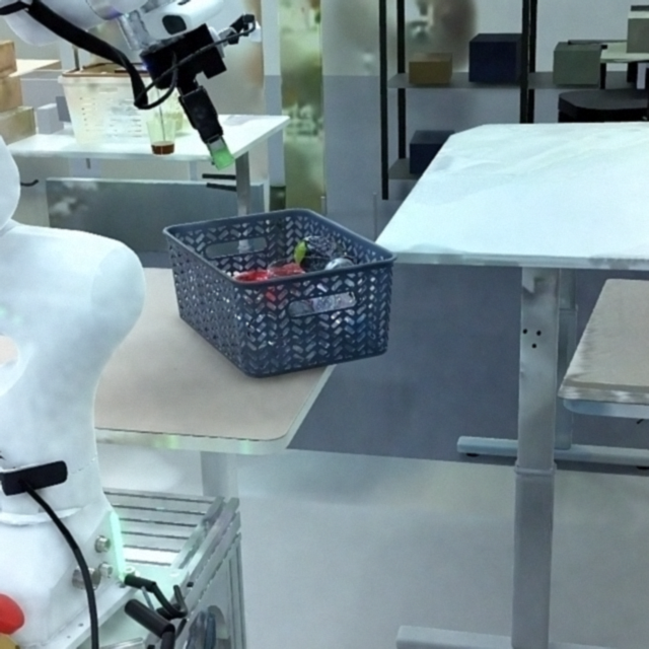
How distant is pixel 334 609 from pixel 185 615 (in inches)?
54.53

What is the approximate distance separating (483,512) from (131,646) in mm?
1882

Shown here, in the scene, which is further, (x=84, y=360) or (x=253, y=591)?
(x=253, y=591)

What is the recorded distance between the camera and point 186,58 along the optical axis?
140.5 cm

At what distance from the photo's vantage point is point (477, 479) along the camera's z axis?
311.7 centimetres

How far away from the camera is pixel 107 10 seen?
136.1 cm

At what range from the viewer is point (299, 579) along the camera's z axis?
269.2 cm

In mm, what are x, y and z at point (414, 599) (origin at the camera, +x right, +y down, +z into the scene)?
(191, 586, 2602)

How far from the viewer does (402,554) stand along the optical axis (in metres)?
2.780

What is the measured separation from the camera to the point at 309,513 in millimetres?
2973

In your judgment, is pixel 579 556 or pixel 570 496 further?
pixel 570 496

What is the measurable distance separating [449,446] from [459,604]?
30.32 inches

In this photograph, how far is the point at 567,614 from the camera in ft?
8.314

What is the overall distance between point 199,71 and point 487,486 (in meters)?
1.837

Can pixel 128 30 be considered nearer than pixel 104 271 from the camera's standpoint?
No

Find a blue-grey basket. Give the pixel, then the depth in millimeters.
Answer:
(340,349), 1558 millimeters

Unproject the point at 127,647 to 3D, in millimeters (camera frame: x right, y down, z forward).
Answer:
(-187, 307, 1161)

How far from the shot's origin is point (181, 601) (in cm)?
127.8
